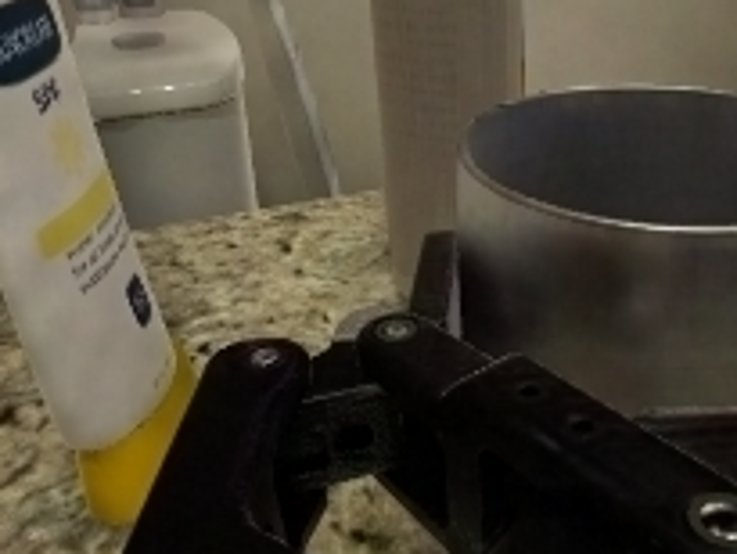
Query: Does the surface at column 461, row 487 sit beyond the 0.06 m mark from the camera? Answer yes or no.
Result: Yes
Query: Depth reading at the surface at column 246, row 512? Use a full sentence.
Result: Along the camera's viewing axis, the surface at column 246, row 512 is 0.087 m out.
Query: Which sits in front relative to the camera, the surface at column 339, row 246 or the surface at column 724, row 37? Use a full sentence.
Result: In the comparison between the surface at column 339, row 246 and the surface at column 724, row 37, the closer to the camera is the surface at column 339, row 246.
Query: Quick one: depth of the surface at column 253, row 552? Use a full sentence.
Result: The z-distance from the camera to the surface at column 253, row 552 is 0.080 m.
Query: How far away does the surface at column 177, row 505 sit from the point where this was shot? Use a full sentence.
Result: In camera coordinates, the surface at column 177, row 505 has a depth of 0.088 m.
